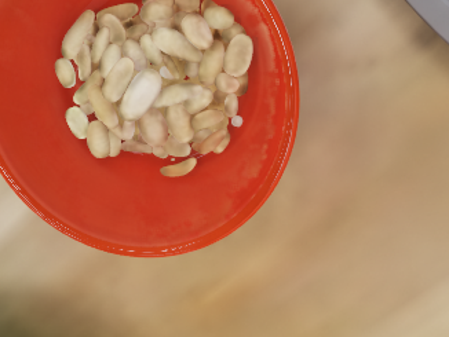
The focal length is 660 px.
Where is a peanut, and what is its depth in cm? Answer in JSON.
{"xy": [83, 25], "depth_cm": 23.8}
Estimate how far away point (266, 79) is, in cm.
23.4
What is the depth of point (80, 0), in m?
0.239
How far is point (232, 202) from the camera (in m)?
0.225
